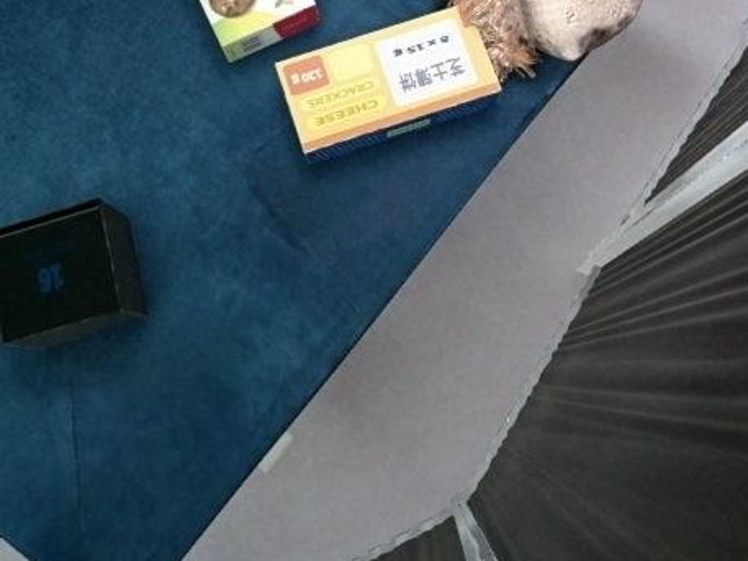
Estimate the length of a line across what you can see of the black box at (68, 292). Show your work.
Actual span ≈ 11.9 cm
Edge pixels: (45, 214), (82, 336)
Span in pixels = √((82 − 45)² + (336 − 214)²) = 127 px
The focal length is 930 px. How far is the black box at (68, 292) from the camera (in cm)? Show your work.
Distance = focal length × actual span ÷ span in pixels = 930 × 11.9 ÷ 127 = 87.1 cm
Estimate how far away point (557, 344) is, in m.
1.478
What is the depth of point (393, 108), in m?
0.881
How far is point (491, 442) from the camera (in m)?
1.505
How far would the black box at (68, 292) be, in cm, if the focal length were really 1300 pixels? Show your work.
Distance = focal length × actual span ÷ span in pixels = 1300 × 11.9 ÷ 127 = 121.8 cm
